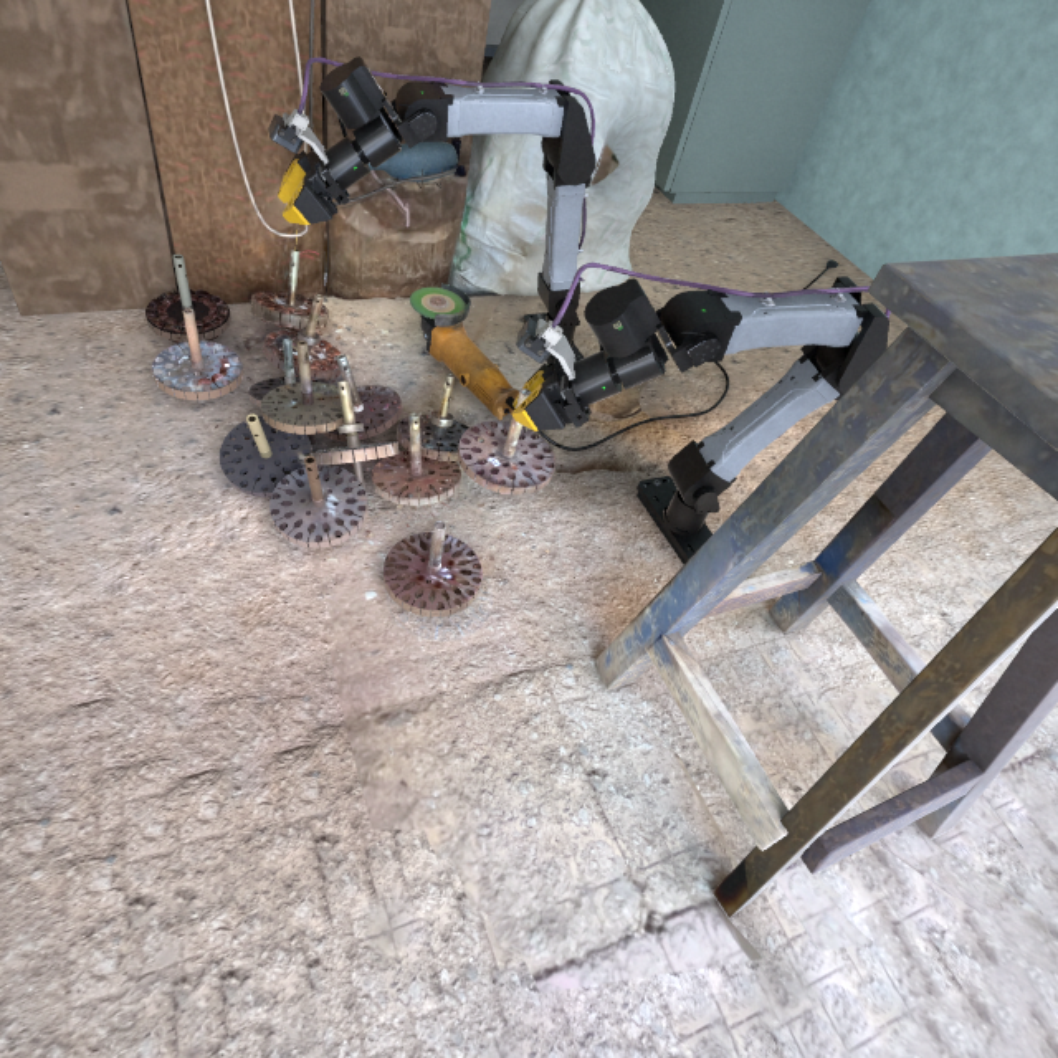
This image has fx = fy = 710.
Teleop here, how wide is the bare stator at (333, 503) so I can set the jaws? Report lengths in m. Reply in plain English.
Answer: To fit around the bare stator at (333, 503), the fingers should spread 0.14 metres.
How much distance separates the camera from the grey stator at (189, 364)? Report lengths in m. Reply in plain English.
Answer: The grey stator at (189, 364) sits 1.19 metres from the camera.
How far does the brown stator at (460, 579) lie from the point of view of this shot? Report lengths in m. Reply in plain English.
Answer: From the lens, the brown stator at (460, 579) is about 1.00 metres away.
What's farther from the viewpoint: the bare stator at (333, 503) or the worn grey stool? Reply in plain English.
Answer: Comparing the bare stator at (333, 503) with the worn grey stool, the object at greater depth is the bare stator.
